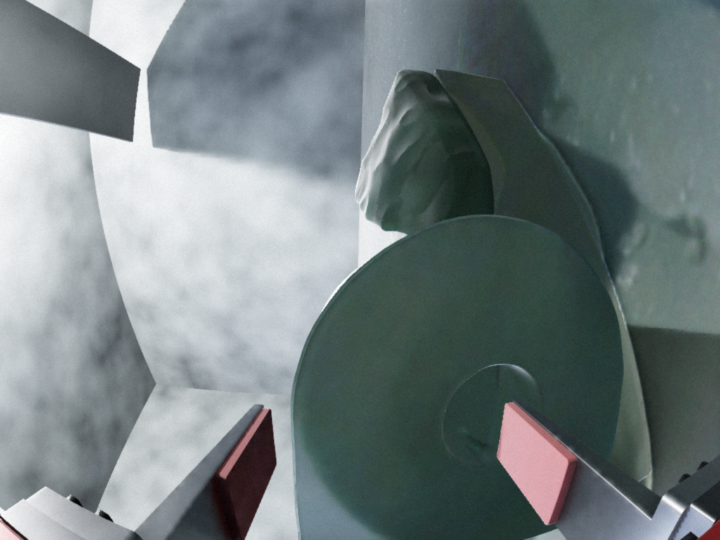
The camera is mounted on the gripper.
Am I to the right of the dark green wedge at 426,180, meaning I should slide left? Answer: No
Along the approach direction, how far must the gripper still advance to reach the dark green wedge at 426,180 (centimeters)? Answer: 19.4 centimeters
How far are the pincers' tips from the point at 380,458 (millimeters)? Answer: 14 millimeters
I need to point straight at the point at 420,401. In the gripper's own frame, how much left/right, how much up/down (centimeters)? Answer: Right by 1.1 centimeters, up by 1.1 centimeters
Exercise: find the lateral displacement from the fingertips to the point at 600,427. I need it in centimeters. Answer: Right by 10.6 centimeters
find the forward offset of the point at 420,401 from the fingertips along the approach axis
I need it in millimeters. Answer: 9 millimeters
